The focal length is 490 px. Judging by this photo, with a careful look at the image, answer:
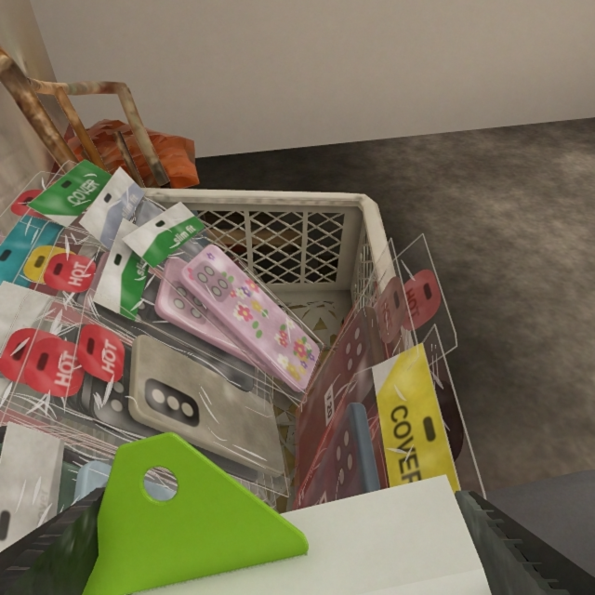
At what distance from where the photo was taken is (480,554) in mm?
77

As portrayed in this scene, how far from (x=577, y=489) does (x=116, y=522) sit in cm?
103.1

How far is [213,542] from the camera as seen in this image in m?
0.08

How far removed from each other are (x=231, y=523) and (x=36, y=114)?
57.1 centimetres

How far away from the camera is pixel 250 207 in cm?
53.6

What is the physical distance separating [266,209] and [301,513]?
468mm

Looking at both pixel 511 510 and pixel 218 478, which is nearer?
pixel 218 478

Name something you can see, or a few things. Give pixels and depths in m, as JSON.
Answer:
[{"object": "chair", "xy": [22, 87], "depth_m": 0.524}, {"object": "white basket", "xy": [361, 221], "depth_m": 0.551}, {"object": "pink floral phone case packet", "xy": [200, 251], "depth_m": 0.468}]

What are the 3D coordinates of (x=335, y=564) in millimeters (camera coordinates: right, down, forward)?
(6, 40, 74)

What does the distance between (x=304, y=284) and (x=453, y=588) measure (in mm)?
538

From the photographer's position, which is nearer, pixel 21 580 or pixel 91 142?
pixel 21 580

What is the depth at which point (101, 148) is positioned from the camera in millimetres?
1276

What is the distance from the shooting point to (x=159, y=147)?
1.27 m

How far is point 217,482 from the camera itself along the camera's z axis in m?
0.08

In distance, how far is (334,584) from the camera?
0.07m

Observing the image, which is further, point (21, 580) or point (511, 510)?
point (511, 510)

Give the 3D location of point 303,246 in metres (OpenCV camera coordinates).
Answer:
(0.007, -0.058, 0.568)

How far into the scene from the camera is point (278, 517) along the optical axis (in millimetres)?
79
